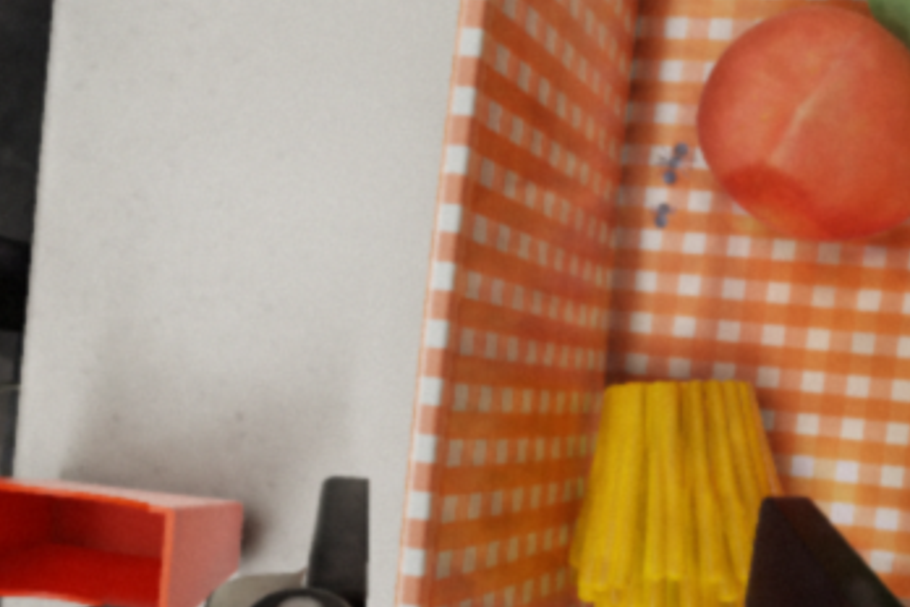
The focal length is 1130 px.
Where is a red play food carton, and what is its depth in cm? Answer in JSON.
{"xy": [147, 532], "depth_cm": 32.8}
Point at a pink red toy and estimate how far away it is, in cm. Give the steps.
Location: (838, 158)
Edge pixels: (818, 5), (818, 240)
Size in the image = 240 - 5 = 235 px
True size ≈ 4.9 cm
Distance from the camera = focal length · true size / size in the image = 1130 · 4.9 / 235 = 23.6 cm
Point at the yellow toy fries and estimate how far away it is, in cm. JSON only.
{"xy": [699, 467], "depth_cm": 26.3}
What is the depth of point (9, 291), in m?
0.974
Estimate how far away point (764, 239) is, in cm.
28.2
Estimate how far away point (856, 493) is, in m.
0.280
